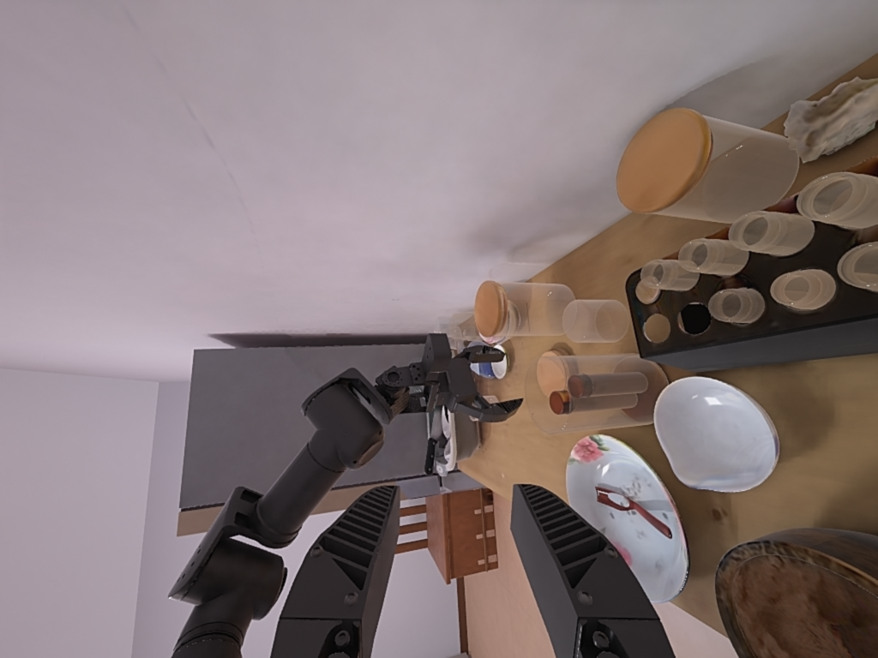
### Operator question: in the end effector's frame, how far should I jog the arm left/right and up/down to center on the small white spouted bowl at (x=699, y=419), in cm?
right: 29.4 / down: 6.1

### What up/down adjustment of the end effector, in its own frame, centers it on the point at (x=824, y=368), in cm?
up: 2.3

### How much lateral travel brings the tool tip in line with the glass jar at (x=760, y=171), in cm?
right: 27.2

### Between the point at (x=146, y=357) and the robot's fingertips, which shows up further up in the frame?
the point at (x=146, y=357)

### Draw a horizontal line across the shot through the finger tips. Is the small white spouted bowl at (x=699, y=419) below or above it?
above

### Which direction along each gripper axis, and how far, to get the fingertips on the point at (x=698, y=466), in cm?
right: 28.3 / down: 10.8 / forward: 19.2

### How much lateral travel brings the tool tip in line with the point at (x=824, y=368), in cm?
right: 32.7

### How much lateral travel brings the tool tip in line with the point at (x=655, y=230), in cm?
right: 28.3

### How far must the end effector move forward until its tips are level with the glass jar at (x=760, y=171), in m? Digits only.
0.161

